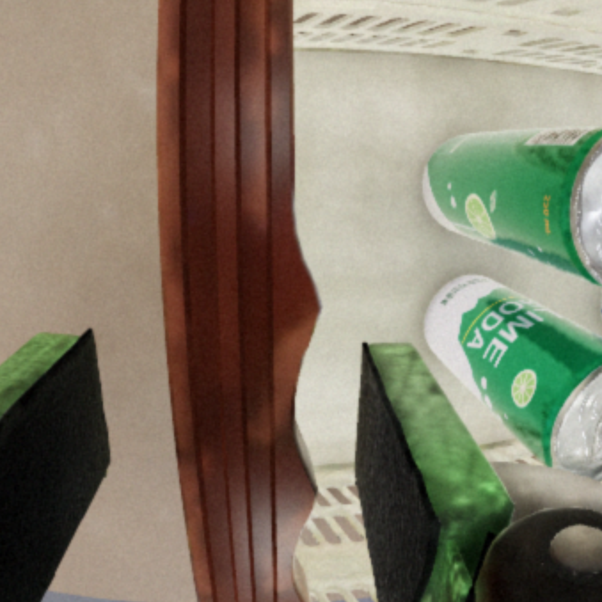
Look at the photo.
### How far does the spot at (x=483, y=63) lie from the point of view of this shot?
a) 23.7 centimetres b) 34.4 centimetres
a) 23.7 centimetres

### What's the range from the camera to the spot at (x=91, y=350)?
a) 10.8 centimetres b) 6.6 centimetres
b) 6.6 centimetres

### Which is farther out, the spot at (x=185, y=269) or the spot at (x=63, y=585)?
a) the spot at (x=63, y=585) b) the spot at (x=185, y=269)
a) the spot at (x=63, y=585)

